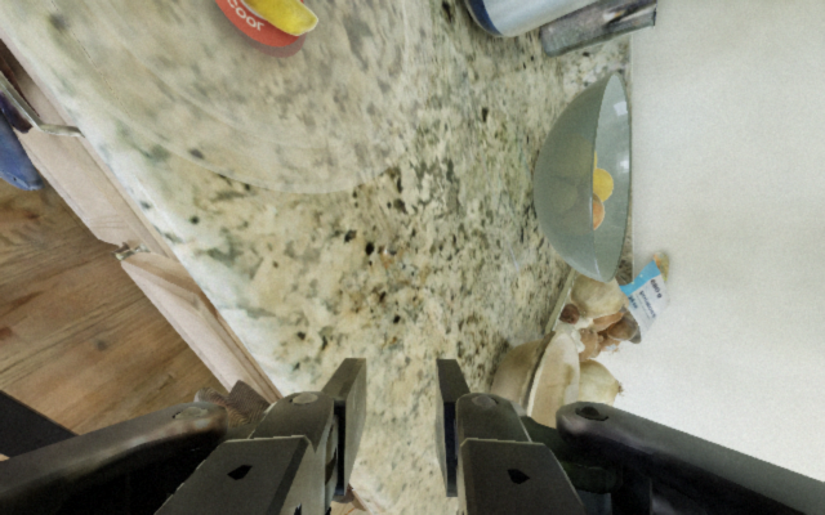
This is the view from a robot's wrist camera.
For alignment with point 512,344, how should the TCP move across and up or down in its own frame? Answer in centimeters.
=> Right 15.3 cm, then down 6.8 cm
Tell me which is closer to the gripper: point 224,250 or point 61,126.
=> Point 224,250
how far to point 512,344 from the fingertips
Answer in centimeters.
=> 40.5 cm
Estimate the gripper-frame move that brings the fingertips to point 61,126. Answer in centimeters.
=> Left 22.2 cm, then up 13.3 cm, then forward 8.9 cm
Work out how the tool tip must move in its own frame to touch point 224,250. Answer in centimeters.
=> Left 9.7 cm, then up 5.1 cm, then forward 6.1 cm
